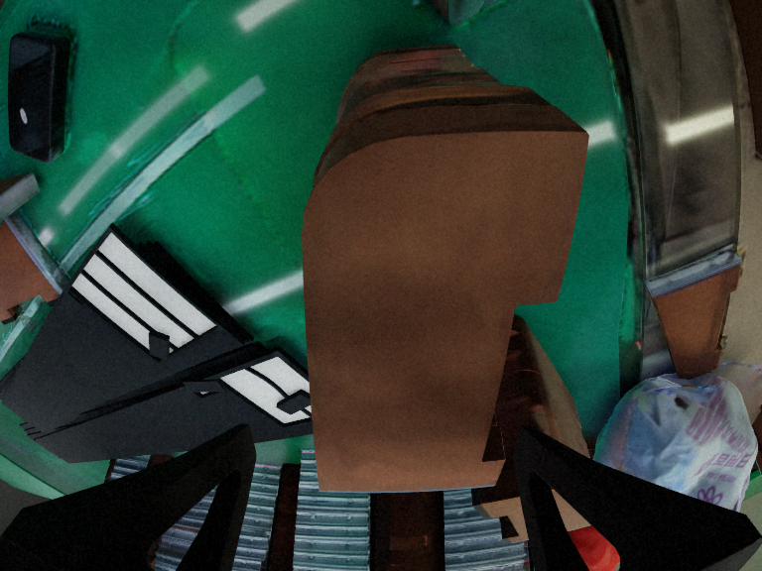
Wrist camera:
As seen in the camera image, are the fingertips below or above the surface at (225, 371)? below
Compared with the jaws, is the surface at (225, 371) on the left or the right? left
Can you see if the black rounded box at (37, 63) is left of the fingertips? yes
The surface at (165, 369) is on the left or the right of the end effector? left
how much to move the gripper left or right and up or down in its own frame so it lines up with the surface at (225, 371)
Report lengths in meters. left 0.122 m / down 0.068 m
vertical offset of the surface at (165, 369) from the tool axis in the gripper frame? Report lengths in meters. down 0.073 m
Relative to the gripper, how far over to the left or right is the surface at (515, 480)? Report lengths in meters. right 0.066 m
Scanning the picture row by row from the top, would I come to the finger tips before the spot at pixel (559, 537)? yes
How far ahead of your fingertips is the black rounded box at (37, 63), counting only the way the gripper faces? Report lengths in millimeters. 59 mm
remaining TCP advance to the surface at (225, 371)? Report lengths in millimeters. 148 mm
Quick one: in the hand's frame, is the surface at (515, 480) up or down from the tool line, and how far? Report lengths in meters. down 0.067 m
